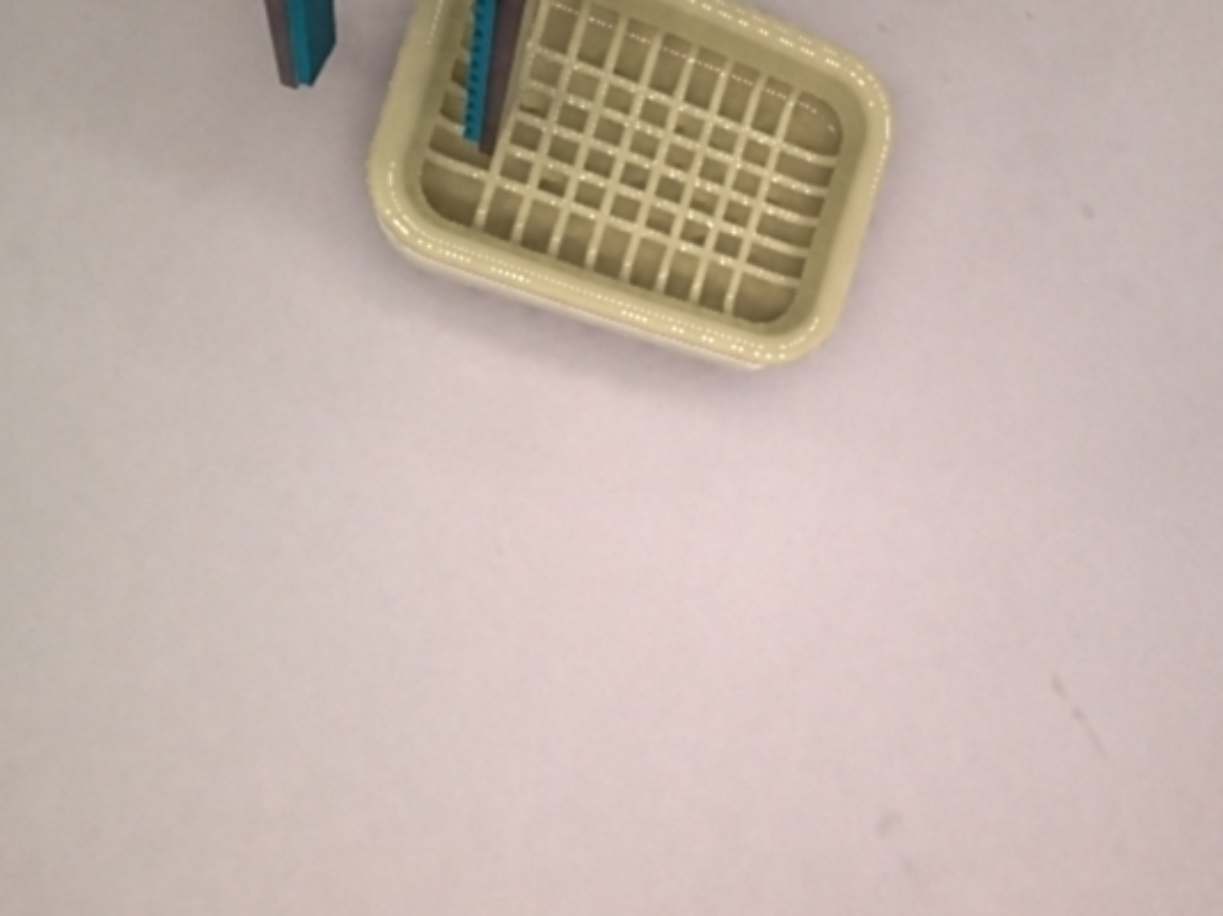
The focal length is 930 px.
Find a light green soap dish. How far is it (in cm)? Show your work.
Pixel: (708, 8)
Edge pixels: (396, 67), (869, 218)
Size in pixels = sqrt((869 - 396)^2 + (218 - 67)^2) = 497 px
Real size ≈ 12.1 cm
Distance from the camera = focal length * real size / size in pixels = 930 * 12.1 / 497 = 22.6 cm
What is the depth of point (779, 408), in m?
0.278
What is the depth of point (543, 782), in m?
0.270
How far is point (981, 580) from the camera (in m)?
0.300
